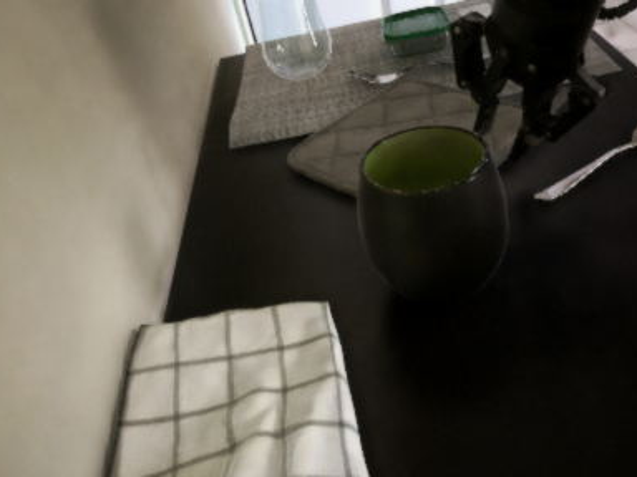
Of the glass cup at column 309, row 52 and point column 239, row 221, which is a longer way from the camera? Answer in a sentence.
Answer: The glass cup at column 309, row 52 is the farther one.
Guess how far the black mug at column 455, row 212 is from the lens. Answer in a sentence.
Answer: Its depth is about 15.1 in.
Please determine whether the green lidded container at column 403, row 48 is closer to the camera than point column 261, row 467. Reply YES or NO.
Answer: NO
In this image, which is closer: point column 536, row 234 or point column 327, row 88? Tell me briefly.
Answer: Point column 536, row 234.
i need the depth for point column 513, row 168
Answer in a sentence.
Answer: I'd estimate 22.4 in.
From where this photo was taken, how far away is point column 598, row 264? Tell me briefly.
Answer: 17.7 in or so.
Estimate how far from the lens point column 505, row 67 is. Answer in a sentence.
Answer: The camera is 19.0 in from point column 505, row 67.
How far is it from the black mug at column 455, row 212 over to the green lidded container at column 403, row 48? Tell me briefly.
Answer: Straight line: 18.5 in.
